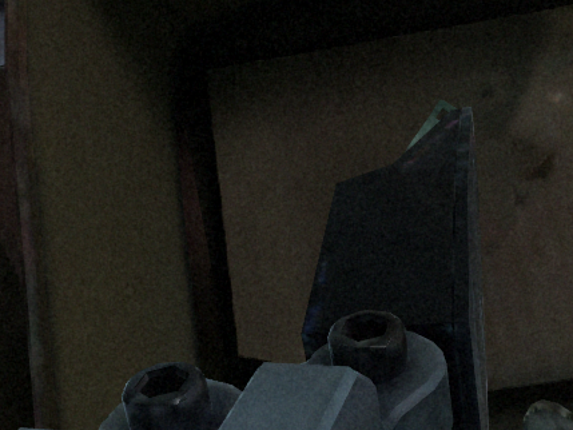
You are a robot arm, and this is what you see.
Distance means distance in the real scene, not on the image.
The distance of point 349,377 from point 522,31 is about 285 mm.
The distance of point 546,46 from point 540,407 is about 111 mm.
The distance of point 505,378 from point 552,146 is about 71 mm.
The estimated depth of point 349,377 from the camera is 61 mm.
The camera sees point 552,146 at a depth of 321 mm.
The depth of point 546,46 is 328 mm.
